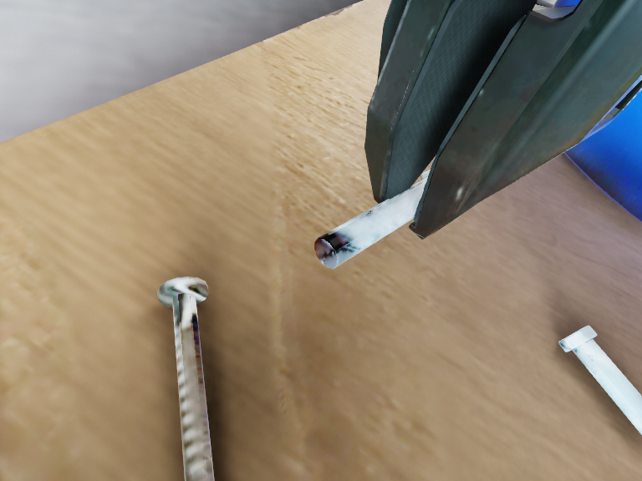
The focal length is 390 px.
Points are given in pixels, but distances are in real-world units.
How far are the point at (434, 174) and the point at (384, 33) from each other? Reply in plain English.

Straight-line distance, the point at (434, 174) to the point at (384, 33): 2.8cm.

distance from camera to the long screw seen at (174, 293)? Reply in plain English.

The range from the camera to the long screw seen at (174, 293) is 10.3cm.

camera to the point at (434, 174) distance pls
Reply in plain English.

The image puts the point at (434, 174) at a depth of 7.3cm.

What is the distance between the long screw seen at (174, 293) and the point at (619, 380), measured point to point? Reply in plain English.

The distance from the long screw seen at (174, 293) to the point at (619, 380) is 13.9cm.

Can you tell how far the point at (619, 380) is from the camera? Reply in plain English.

The point at (619, 380) has a depth from the camera of 12.4cm.

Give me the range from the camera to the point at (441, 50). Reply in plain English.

From where the picture was taken, the point at (441, 50) is about 6.2cm away.

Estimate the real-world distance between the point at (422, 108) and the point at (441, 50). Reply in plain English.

The point at (422, 108) and the point at (441, 50) are 1.2cm apart.

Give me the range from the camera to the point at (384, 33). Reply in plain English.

From where the picture was taken, the point at (384, 33) is about 7.4cm away.

